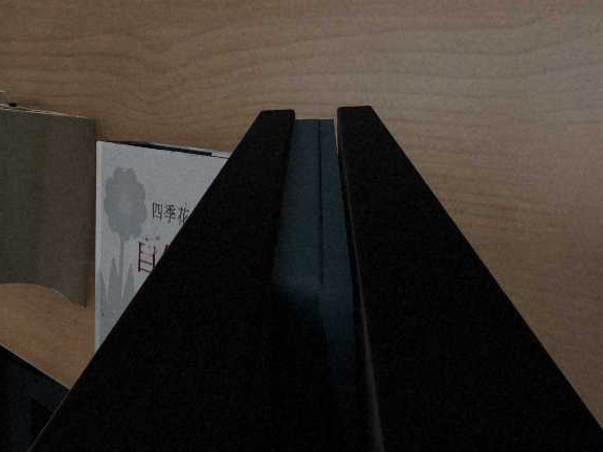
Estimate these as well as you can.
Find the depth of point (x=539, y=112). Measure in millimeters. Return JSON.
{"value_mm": 203}
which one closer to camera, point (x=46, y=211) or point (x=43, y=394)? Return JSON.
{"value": "point (x=46, y=211)"}
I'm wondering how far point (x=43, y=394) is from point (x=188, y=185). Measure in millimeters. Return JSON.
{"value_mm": 1688}
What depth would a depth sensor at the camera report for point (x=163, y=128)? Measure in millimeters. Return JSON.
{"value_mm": 334}
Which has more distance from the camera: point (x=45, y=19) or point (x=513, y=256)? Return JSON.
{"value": "point (x=45, y=19)"}
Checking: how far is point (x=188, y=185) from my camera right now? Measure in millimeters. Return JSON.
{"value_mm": 265}
